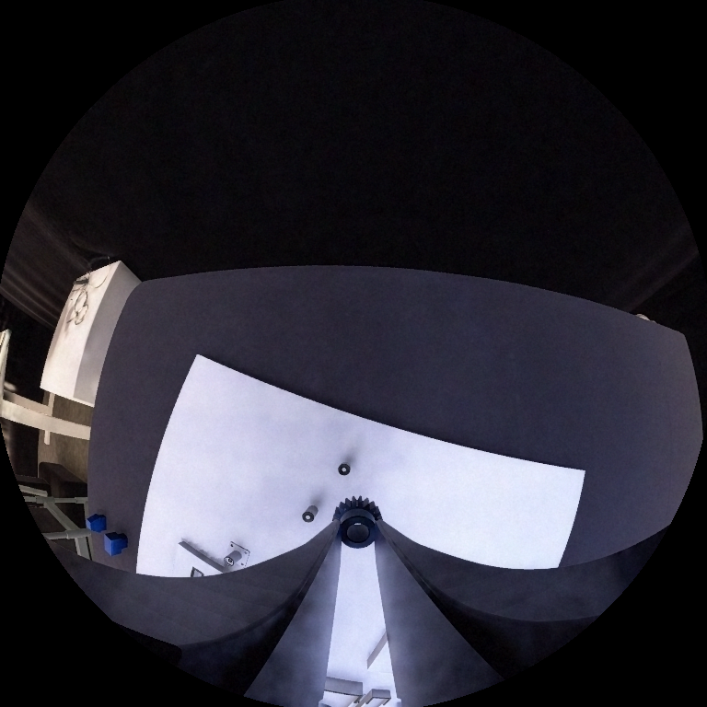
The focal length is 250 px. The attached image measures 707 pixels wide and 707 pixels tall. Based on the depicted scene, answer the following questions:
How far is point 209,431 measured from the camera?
0.168 m

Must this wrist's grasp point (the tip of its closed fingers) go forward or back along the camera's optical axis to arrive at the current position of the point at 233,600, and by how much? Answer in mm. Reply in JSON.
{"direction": "back", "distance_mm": 67}

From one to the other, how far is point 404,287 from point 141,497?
0.329 m

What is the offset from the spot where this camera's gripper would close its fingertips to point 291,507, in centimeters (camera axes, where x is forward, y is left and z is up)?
(6.7, 4.5, -4.0)

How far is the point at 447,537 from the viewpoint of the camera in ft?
0.453

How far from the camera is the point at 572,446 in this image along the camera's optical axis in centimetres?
16.2

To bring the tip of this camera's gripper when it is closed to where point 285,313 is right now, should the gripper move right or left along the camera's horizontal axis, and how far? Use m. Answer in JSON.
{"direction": "left", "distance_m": 0.061}

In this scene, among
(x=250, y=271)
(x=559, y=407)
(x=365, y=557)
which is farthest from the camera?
(x=250, y=271)

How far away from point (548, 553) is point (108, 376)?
0.493m

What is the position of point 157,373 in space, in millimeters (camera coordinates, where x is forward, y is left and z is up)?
(192, 194, -20)

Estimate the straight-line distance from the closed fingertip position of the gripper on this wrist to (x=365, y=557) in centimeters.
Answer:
9.2

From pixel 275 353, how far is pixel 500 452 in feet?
0.666

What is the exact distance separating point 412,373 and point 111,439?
0.316 m

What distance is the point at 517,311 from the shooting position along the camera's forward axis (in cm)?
21.5

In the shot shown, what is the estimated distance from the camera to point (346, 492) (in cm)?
15.4

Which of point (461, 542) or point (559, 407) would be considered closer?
point (461, 542)

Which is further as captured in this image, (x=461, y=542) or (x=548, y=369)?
(x=548, y=369)

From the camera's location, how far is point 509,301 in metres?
0.220

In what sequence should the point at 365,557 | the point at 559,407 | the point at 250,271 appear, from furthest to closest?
1. the point at 250,271
2. the point at 559,407
3. the point at 365,557

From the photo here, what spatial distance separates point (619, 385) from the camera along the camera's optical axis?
181 millimetres

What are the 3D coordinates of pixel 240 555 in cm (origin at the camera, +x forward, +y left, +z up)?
(12.9, 8.5, -15.2)

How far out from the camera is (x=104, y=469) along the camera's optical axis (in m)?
0.150

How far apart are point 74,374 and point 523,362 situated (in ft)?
3.085

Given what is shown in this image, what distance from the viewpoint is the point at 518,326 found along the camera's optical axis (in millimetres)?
209

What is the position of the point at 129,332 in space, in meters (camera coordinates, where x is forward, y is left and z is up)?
(0.210, 0.267, 0.025)

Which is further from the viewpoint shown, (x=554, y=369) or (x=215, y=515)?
(x=554, y=369)

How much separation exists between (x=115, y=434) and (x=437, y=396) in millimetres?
323
